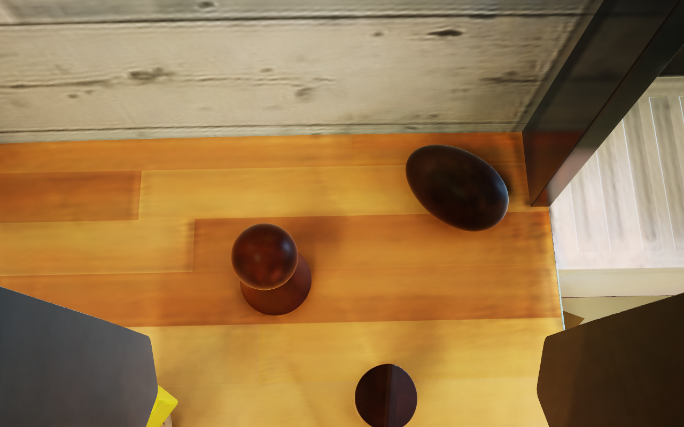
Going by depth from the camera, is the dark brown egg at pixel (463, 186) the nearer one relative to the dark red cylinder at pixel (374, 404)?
No
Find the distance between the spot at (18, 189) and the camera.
Approx. 382 millimeters
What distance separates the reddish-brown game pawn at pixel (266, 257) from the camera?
Approx. 296 millimeters
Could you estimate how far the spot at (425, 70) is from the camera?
Approx. 321 millimeters
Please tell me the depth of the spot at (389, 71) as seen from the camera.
Approx. 322 millimeters
